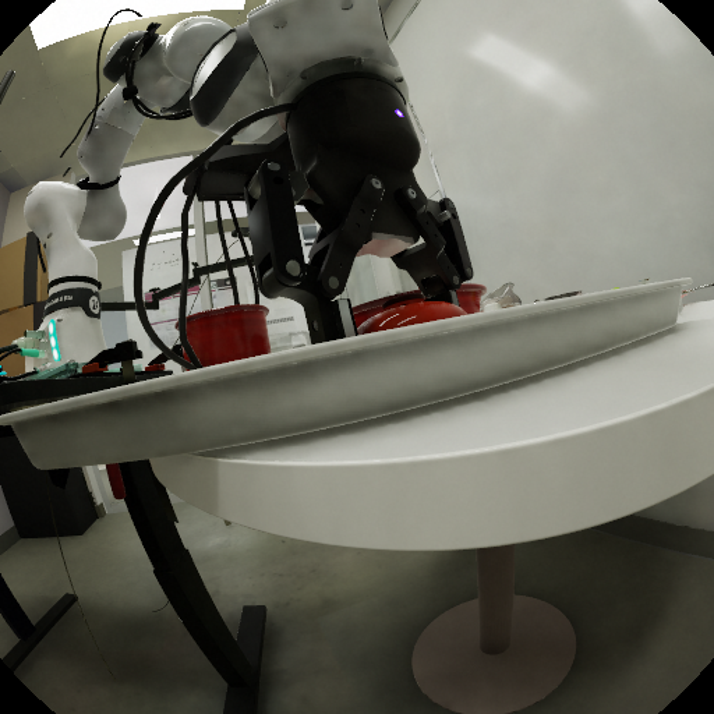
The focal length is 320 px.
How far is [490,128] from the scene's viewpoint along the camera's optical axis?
88.5 cm

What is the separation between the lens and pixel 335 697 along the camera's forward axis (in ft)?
1.424

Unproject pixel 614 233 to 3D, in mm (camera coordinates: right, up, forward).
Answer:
(686, 329, 621)

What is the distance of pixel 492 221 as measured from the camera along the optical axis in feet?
3.348

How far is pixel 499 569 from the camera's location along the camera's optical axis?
45.2 cm

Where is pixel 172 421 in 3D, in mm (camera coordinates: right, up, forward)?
(-68, -24, 103)

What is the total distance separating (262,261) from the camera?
12.9cm

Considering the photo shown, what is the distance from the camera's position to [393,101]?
0.446 ft

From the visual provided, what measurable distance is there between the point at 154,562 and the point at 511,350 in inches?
24.61

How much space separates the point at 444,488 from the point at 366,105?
170 mm

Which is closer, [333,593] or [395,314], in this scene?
[395,314]

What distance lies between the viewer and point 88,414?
0.094 metres

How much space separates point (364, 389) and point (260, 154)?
18.0 centimetres

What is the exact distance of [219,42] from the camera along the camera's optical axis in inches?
6.15

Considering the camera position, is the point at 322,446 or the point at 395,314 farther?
the point at 395,314

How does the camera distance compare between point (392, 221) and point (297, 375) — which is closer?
point (297, 375)
